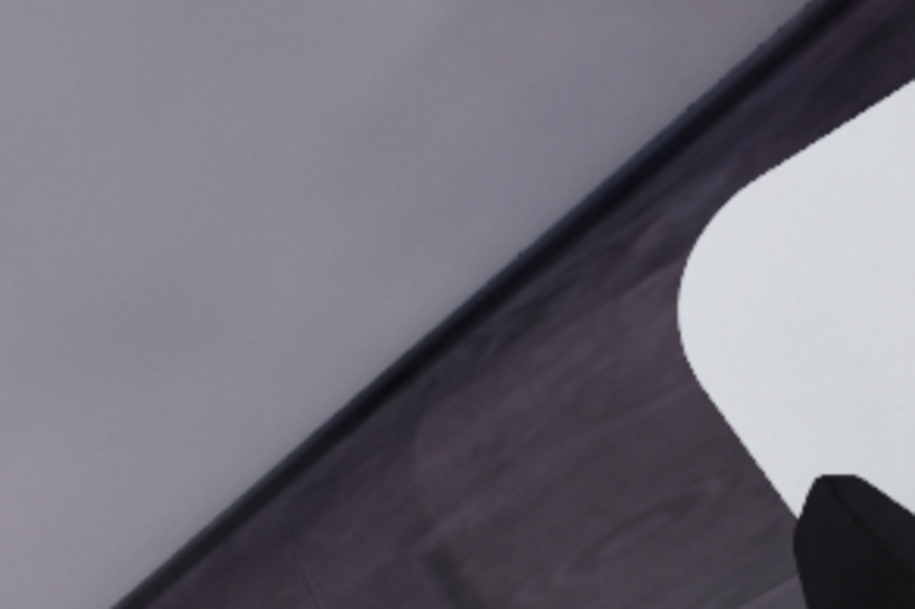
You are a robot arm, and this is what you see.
How far are the gripper fingertips from point [785, 429], in meters? Format: JSON Answer: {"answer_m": 0.280}
From the wrist camera, does point [907, 229] show up left or right of the gripper? Format: JSON Answer: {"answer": "right"}
How far is point [907, 229] beyond where the jaws currently end, along the gripper axis, in meters? Format: JSON Answer: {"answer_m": 0.217}
